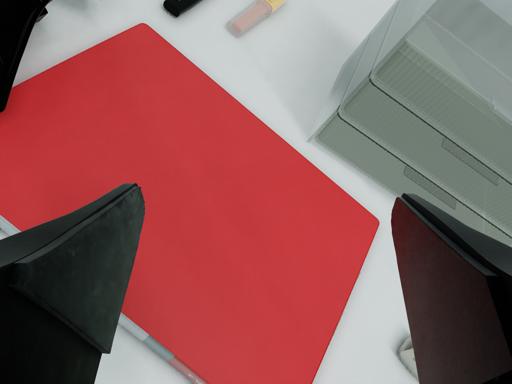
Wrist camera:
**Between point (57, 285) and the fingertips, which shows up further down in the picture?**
point (57, 285)

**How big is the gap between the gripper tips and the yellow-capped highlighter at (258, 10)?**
0.428 meters

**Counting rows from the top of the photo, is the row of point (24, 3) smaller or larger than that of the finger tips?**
smaller

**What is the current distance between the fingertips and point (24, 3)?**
0.278 meters

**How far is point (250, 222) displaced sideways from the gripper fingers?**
left: 0.021 meters

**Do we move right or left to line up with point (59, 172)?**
left

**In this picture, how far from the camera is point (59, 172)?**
0.323 meters

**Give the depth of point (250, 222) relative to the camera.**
0.381 meters

